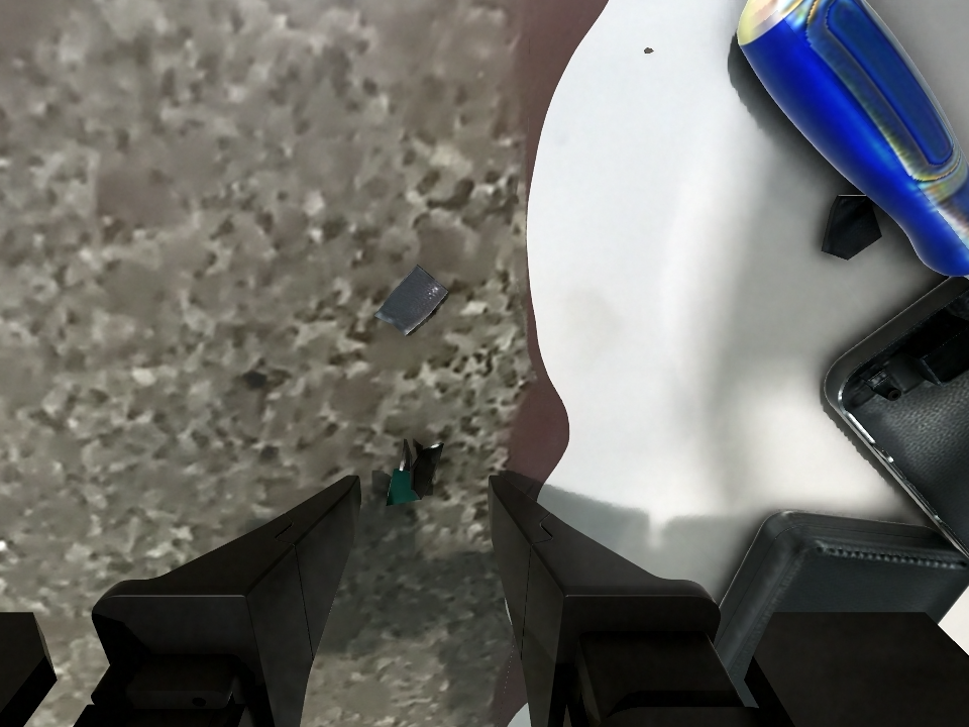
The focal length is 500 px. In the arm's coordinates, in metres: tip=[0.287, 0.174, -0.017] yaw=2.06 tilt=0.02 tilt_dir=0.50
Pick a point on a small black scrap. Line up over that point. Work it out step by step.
Small black scrap: pixel (841, 235)
Going straight down, the gripper lands at: (425, 470)
Offset right in the picture ≈ 0.119 m
Offset up in the picture ≈ 0.077 m
Picture right, in the arm's axes = (cos(yaw), sin(yaw)) = (cos(2.06), sin(2.06)) = (-0.470, 0.883)
Picture up, in the arm's axes = (-sin(yaw), cos(yaw)) = (-0.883, -0.470)
Move = offset right × picture right + offset up × picture up = 0.119 × (-0.470, 0.883) + 0.077 × (-0.883, -0.470) = (-0.124, 0.069) m
Goal = tip + move = (0.287, 0.174) + (-0.124, 0.069) = (0.163, 0.243) m
Distance to move = √((-0.124)² + 0.069²) = 0.142 m
Lined up already (within 0.02 m)? 0.142 ≥ 0.02, so no
